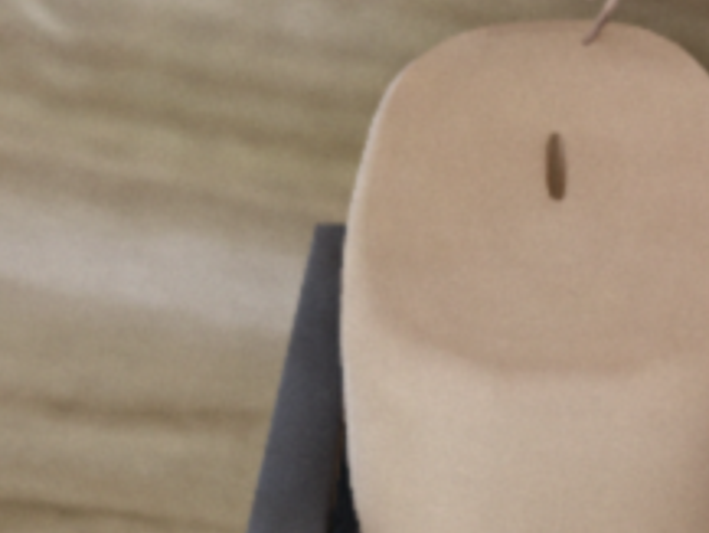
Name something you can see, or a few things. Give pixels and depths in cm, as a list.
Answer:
- beige rounded block (570, 302): 10.0 cm

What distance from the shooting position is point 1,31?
17.4cm

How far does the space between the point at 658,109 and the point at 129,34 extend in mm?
68

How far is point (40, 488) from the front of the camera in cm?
20.2

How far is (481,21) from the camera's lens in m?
0.174

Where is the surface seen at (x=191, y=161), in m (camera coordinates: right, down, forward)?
(-0.018, -0.012, 0.182)

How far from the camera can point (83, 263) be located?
18.8 cm

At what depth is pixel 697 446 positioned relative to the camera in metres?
0.093

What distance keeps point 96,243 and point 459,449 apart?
0.100m

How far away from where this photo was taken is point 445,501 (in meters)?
0.095

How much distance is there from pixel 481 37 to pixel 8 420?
0.274 ft

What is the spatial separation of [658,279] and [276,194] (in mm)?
86

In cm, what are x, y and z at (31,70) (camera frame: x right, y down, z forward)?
(-3.4, -2.1, 17.6)

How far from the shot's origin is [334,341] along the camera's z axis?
4.67 inches

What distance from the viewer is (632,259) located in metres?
0.106
